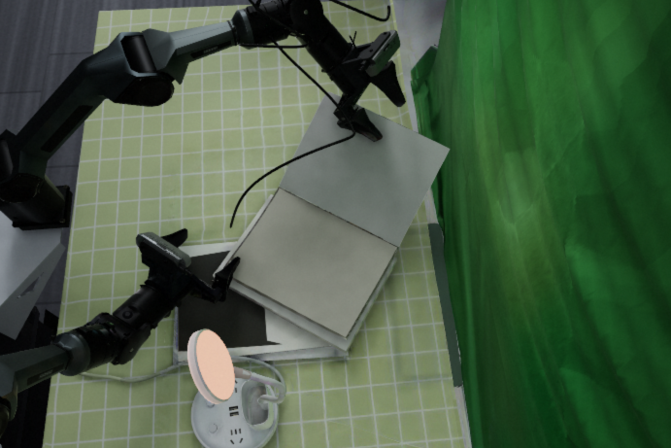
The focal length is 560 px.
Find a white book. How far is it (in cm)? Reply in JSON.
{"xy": [319, 258], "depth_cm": 95.8}
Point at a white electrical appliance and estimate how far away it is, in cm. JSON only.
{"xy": [250, 412], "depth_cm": 86.9}
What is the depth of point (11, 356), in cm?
63.5
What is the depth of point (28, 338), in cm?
146.2
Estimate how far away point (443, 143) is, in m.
1.041
